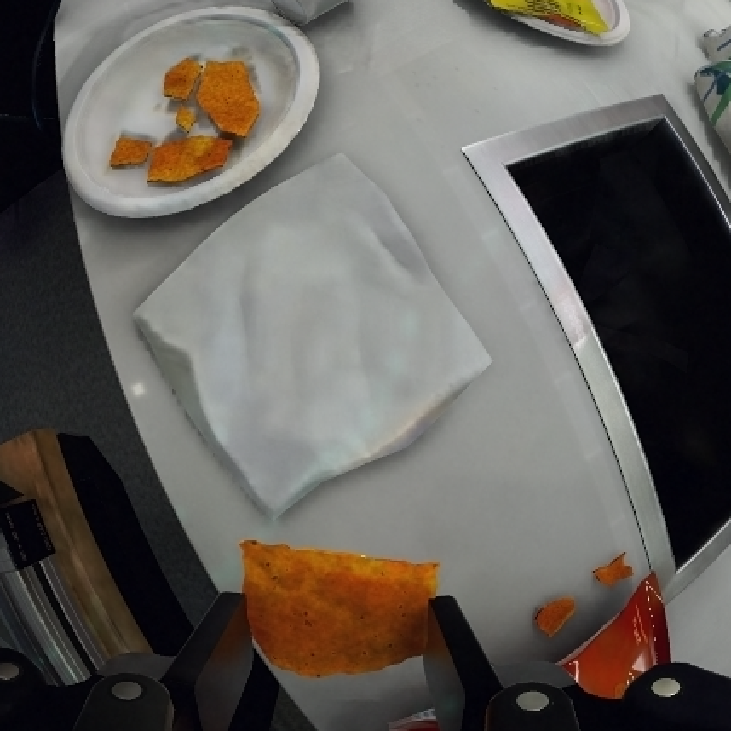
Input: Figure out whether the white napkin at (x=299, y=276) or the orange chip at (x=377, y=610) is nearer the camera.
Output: The orange chip
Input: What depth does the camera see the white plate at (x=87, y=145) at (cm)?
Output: 17.4 cm
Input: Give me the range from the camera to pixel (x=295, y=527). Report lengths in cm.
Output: 17.6 cm
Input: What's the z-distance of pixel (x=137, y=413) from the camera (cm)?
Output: 17.6 cm
